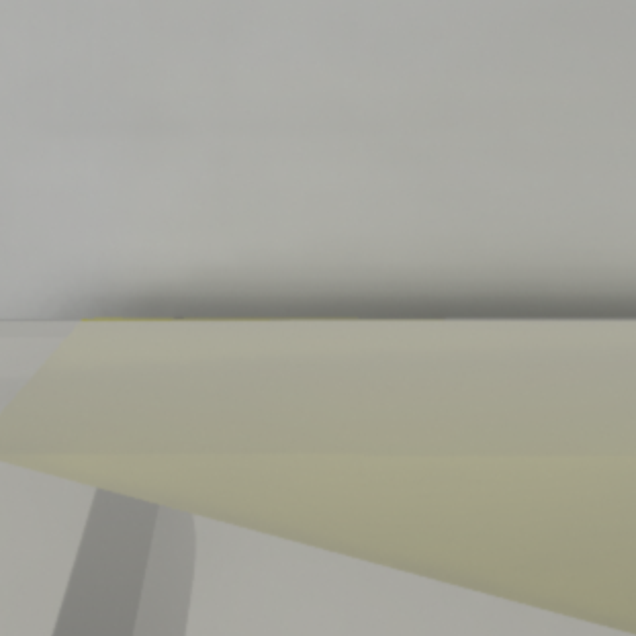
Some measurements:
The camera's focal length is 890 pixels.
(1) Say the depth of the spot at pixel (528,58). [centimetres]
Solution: 9 cm
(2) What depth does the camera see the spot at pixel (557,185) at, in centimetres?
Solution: 10 cm
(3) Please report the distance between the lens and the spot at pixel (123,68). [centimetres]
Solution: 9 cm
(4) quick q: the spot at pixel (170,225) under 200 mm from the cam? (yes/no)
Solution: yes
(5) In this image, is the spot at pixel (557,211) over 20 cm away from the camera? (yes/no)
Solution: no
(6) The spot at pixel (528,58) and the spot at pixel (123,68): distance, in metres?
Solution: 0.04 m
